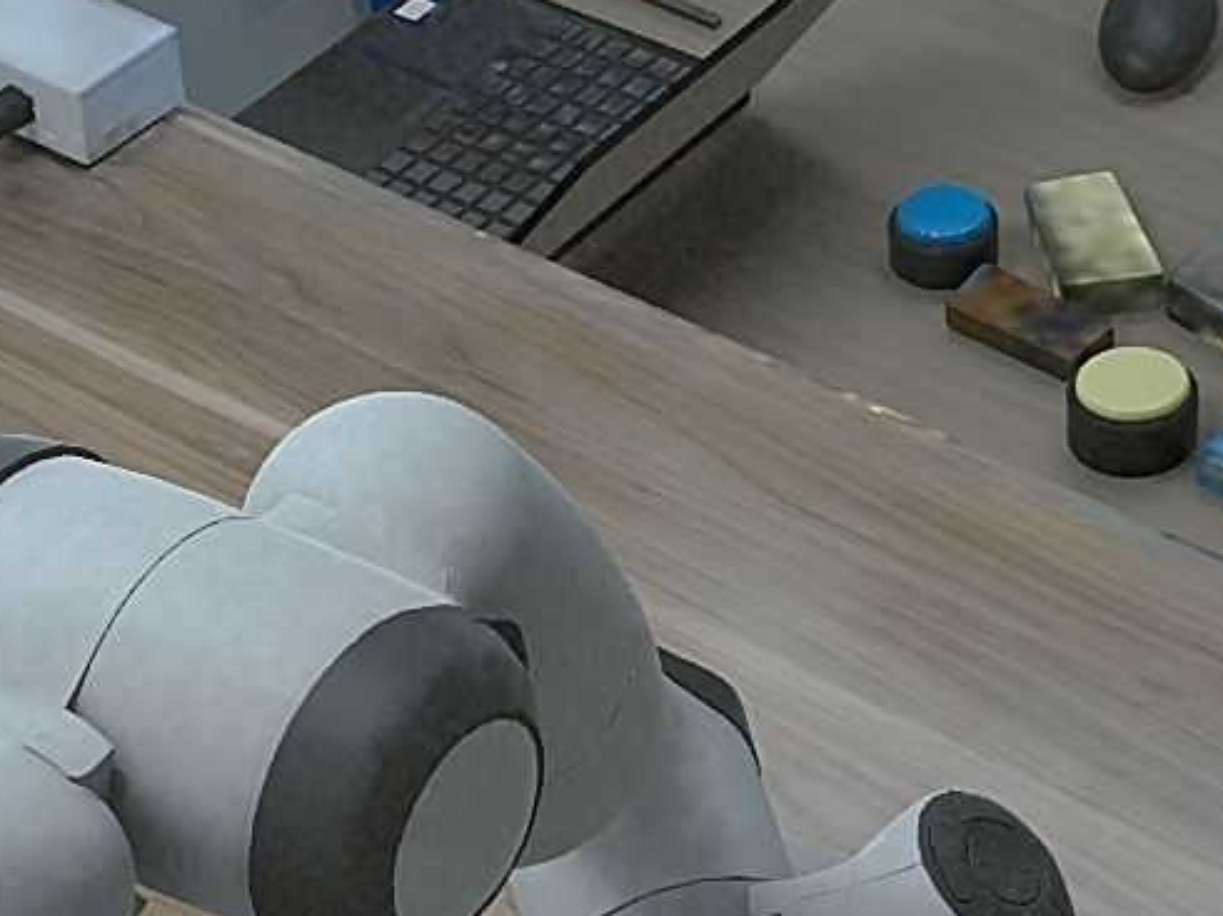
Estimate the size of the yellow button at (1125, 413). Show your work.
Actual size ≈ 6.6 cm
Endpoints: (1065, 413), (1199, 413)
Size in the image = 1199 - 1065 = 134 px
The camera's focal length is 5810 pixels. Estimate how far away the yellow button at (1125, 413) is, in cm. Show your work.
Depth = focal length · actual size / size in the image = 5810 · 6.6 / 134 = 286.2 cm
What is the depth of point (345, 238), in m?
2.784
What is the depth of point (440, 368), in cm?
270.2
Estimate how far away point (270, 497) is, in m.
1.716
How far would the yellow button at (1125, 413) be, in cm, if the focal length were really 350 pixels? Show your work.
Depth = focal length · actual size / size in the image = 350 · 6.6 / 134 = 17.2 cm
